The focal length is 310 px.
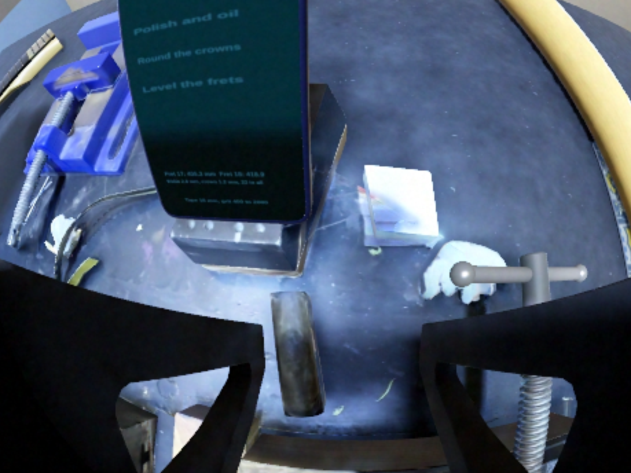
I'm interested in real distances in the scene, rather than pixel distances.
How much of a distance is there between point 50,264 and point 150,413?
0.510 feet

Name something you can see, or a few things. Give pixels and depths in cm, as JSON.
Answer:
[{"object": "phone stand", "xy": [267, 242], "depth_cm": 13.5}, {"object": "small white carton", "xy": [393, 220], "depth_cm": 17.4}, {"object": "blue vice", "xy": [72, 136], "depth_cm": 20.4}, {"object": "dark grey rectangular block", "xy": [296, 387], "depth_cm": 13.3}, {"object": "black phone", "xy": [200, 35], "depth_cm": 8.4}]

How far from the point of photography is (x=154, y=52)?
3.46 inches

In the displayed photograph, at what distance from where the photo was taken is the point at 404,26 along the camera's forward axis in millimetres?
251

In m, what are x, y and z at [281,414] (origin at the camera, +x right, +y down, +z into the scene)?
(-0.022, 0.106, 0.162)

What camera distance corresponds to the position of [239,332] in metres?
0.06

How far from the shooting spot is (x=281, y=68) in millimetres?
91

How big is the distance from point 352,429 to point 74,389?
6.83 inches

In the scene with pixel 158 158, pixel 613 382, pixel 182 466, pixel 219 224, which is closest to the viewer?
pixel 613 382

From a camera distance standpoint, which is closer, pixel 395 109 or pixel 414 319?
pixel 414 319

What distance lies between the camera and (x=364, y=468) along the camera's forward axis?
115 millimetres

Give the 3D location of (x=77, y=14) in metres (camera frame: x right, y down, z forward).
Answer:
(-0.474, -0.399, 0.349)

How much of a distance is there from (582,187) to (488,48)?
171 millimetres

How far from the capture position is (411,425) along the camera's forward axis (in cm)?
15.3

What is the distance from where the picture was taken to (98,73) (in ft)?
0.65

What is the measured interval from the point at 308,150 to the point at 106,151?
0.687 ft

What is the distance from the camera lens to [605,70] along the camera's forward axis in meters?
0.15
